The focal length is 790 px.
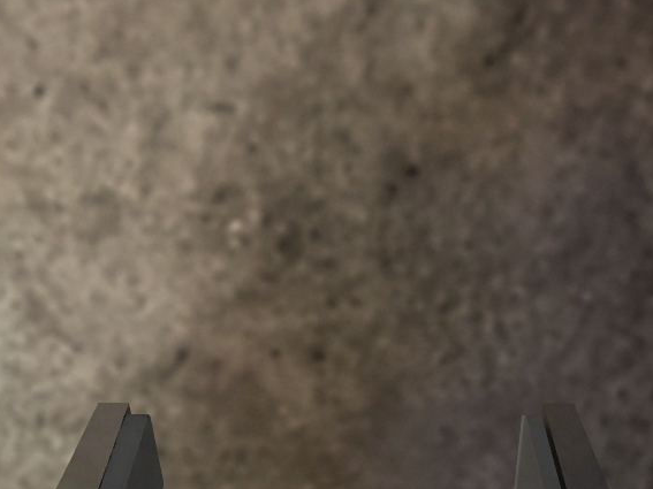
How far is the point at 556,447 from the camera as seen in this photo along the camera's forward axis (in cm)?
9.7

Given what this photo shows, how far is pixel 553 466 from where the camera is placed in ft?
0.308

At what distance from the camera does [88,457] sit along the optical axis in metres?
0.098

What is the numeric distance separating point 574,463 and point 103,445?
0.059 m

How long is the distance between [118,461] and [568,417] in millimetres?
58

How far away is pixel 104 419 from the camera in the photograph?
10.4 cm

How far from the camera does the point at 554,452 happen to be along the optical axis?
0.320 feet

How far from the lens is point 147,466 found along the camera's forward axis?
0.343 ft

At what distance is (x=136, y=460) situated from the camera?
0.099 metres

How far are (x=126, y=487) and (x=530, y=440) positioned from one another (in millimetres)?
50

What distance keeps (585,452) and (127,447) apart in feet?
0.188

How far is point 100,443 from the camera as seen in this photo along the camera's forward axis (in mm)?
100

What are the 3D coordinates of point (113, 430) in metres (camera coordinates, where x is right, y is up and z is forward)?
(-0.027, -0.024, 0.102)

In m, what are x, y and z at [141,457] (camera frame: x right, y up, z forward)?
(-0.024, -0.027, 0.101)

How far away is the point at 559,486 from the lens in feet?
0.300

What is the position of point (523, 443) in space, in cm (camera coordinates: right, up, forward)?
(2.6, -2.7, 10.3)
